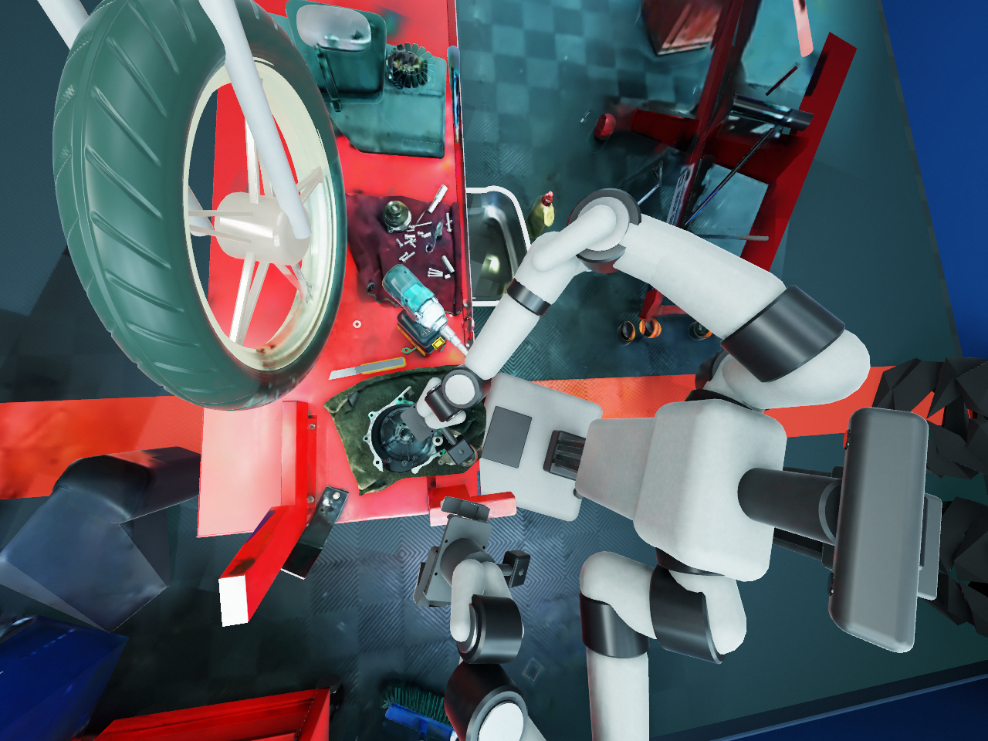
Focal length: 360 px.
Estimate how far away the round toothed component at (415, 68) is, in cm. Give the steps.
Real size: about 12.8 cm
Endpoints: (386, 68), (436, 68)
Size in pixels = 436 - 386 = 50 px
Distance from the camera = focal length * real size / size in pixels = 360 * 12.8 / 50 = 92.2 cm
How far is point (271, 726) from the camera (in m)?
1.090
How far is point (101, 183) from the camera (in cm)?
31.1
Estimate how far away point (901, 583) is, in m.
0.261
